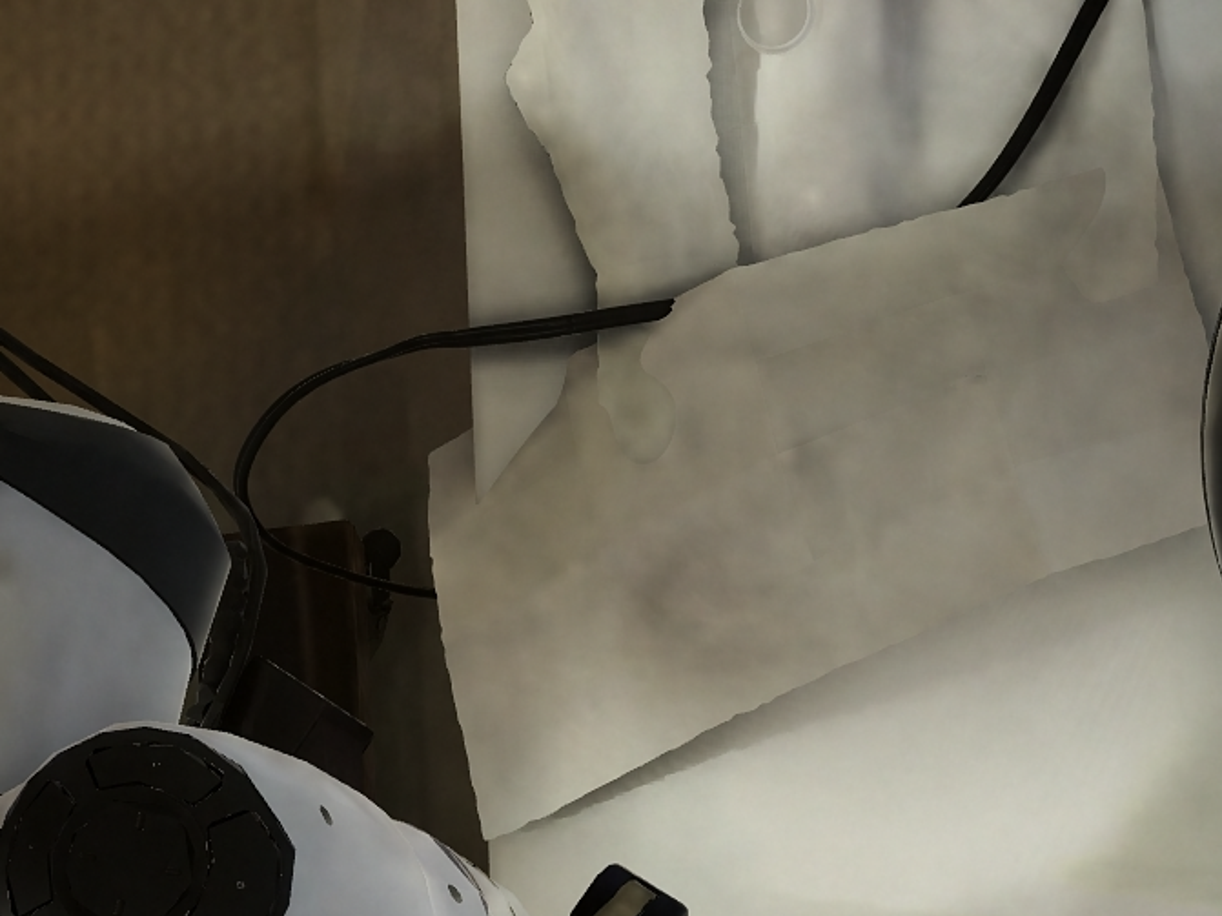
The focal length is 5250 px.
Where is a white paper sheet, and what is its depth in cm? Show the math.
Position in the image: (860, 416)
Endpoints: (442, 629), (1192, 297)
Size in pixels = sqrt((1192 - 442)**2 + (629 - 297)**2) = 820 px
Physical size ~ 26.6 cm
Distance = focal length * physical size / size in pixels = 5250 * 26.6 / 820 = 170.3 cm
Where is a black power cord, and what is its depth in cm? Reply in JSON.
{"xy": [419, 343], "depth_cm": 172.8}
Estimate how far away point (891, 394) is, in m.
1.651
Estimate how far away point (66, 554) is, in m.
1.317
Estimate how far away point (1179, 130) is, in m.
1.686
